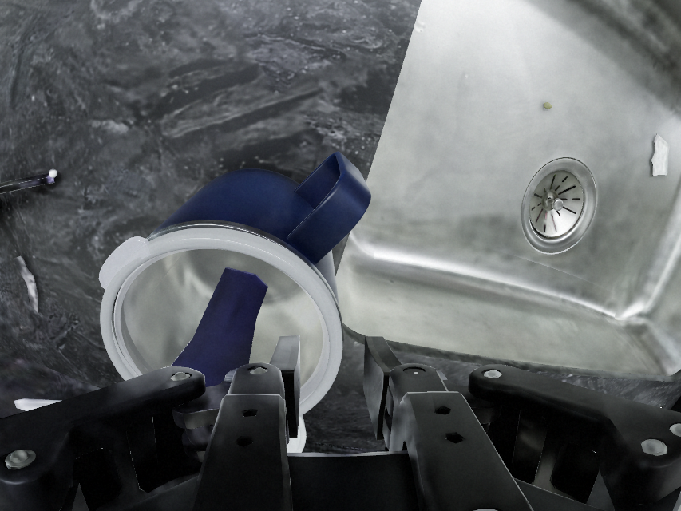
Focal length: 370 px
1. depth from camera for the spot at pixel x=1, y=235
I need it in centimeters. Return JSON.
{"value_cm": 19.8}
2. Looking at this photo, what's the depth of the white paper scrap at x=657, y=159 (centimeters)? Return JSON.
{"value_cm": 35.9}
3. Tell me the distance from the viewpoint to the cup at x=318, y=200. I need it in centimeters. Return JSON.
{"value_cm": 18.0}
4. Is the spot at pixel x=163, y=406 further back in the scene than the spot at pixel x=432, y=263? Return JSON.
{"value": false}
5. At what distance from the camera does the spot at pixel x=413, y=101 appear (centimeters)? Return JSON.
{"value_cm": 32.3}
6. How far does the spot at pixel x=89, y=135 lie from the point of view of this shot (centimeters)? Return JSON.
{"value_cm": 17.9}
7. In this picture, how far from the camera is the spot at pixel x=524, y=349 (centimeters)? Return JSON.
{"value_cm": 32.1}
